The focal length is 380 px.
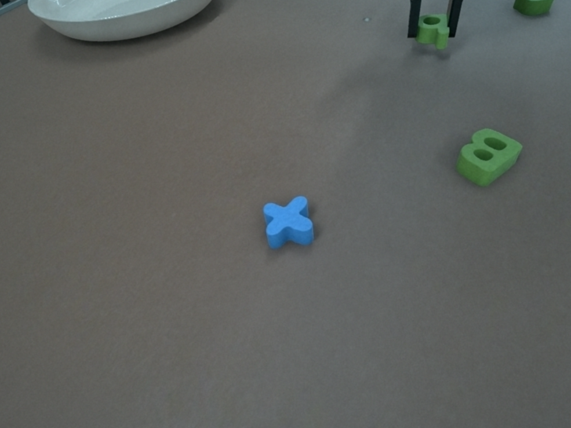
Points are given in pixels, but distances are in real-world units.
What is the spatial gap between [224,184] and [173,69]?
0.15 m

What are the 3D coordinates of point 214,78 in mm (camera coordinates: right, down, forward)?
(-57, -109, 305)

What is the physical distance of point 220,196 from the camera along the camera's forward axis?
21.9 centimetres

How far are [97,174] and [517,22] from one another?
34.9 centimetres

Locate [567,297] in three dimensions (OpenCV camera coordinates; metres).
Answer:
(0.119, 0.036, 0.160)

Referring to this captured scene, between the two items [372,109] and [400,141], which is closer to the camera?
[400,141]

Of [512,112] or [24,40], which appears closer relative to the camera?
[512,112]

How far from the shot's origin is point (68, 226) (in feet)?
0.71

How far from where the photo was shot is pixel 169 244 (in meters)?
0.20

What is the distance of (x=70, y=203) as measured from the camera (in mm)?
228

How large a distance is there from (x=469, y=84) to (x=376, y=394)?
0.22m

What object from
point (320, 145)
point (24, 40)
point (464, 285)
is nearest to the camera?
point (464, 285)

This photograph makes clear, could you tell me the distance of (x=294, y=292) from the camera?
175mm

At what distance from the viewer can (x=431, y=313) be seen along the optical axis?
0.531 feet

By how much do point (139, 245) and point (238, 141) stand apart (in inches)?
3.69

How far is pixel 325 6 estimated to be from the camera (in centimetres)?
37.1

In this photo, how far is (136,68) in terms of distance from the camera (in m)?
0.33

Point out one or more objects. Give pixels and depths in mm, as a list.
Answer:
- green letter [437,30]: 269 mm
